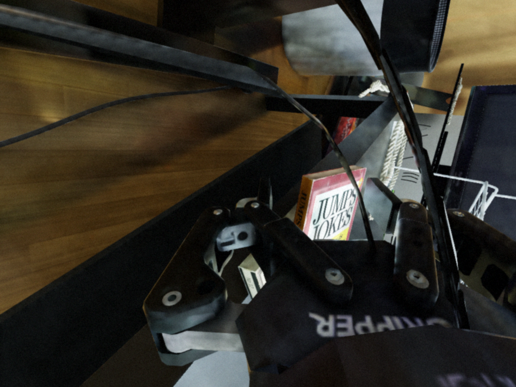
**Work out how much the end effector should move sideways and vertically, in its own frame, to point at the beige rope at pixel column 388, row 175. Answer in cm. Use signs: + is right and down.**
(21.8, 11.9)

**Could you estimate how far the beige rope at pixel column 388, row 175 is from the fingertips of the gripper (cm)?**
39.0

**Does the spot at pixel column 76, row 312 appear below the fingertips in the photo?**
yes

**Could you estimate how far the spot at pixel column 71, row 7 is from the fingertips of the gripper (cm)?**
43.6

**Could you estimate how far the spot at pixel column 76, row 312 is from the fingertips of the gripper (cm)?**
35.3

